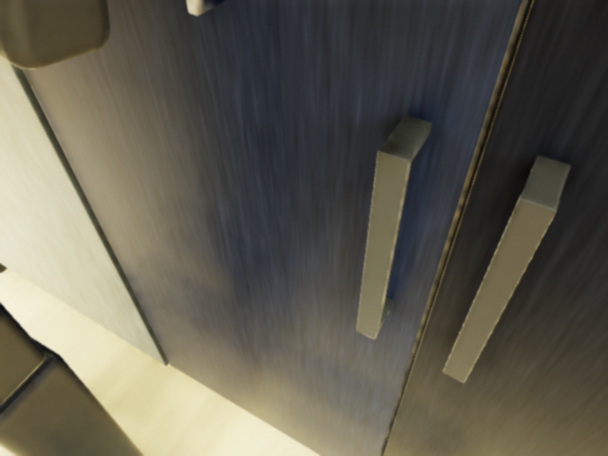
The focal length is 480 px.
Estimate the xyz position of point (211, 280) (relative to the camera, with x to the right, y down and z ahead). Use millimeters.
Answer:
(-76, 43, 398)

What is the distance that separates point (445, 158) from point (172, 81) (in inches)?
5.77

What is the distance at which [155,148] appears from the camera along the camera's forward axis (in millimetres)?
306

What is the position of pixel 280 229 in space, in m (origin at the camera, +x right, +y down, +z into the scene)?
(-0.014, 0.001, 0.294)

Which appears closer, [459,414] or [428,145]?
[428,145]

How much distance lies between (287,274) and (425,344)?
9.9cm

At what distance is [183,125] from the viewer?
274mm

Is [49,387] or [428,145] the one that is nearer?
[428,145]

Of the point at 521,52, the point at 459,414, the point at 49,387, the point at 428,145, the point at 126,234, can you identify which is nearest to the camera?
the point at 521,52

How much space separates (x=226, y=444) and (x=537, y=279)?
0.585 m

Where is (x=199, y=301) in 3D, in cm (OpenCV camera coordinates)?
(-9.6, 6.8, 44.3)

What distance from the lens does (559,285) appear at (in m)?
0.211

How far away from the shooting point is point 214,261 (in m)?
0.371

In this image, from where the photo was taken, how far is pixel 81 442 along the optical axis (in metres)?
0.320

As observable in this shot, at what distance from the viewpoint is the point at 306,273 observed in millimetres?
313

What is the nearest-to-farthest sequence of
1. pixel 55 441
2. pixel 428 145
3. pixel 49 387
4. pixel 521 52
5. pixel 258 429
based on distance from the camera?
1. pixel 521 52
2. pixel 428 145
3. pixel 49 387
4. pixel 55 441
5. pixel 258 429

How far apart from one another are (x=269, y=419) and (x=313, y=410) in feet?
0.409

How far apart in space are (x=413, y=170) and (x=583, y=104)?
70 millimetres

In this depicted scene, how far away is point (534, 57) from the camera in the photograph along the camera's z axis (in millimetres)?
153

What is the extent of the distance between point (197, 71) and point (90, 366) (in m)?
0.667

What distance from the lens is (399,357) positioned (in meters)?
0.324

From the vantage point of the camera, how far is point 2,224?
0.608 metres

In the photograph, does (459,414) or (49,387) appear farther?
(459,414)
